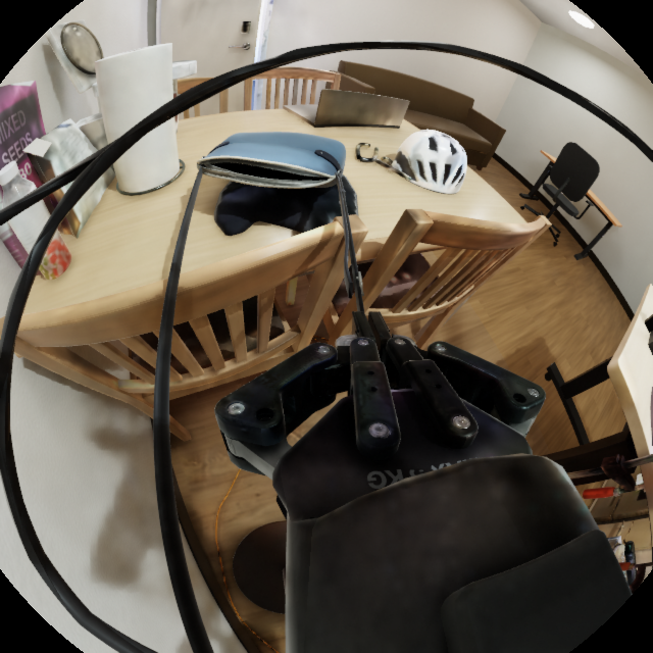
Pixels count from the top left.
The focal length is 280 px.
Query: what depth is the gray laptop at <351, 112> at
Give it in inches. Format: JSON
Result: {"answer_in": 28}
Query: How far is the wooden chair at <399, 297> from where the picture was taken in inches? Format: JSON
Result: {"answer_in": 32}
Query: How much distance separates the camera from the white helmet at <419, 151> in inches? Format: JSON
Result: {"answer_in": 22}
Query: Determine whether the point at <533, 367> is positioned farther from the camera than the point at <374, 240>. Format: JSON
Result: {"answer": true}
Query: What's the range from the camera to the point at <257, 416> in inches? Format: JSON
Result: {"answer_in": 3}
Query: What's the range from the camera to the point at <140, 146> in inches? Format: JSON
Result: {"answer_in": 14}
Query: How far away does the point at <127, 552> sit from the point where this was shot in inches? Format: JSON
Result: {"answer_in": 13}
